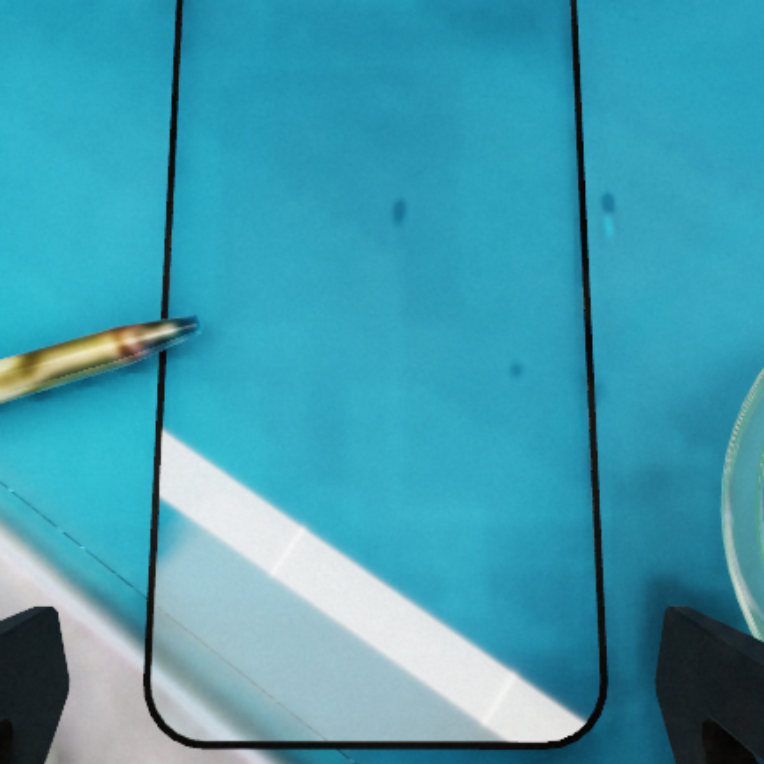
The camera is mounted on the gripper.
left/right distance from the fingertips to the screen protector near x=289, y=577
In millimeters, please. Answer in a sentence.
The horizontal offset in the image from the tool tip to the screen protector near x=289, y=577 is 12 mm to the left.
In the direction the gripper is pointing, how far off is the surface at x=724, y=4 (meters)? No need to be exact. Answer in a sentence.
The approach-axis offset between the TCP and the surface at x=724, y=4 is 0.06 m.
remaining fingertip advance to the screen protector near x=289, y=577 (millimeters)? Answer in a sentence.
For the fingertips to be even with the screen protector near x=289, y=577, the arm must advance 15 mm.
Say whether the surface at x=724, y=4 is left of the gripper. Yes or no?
no
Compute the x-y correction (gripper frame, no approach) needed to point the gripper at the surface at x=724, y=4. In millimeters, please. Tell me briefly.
You'd move 64 mm to the right and 89 mm up.
